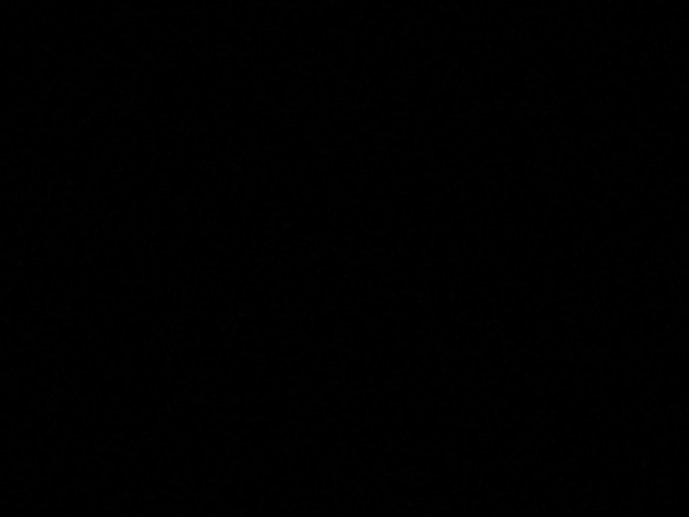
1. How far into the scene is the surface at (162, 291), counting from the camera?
4.26 m
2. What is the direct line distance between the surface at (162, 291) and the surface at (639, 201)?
0.37 m
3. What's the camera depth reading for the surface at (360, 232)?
4.25 m
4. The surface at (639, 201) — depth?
4.24 m
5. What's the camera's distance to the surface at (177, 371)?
4.27 m
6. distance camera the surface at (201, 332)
4.27 m
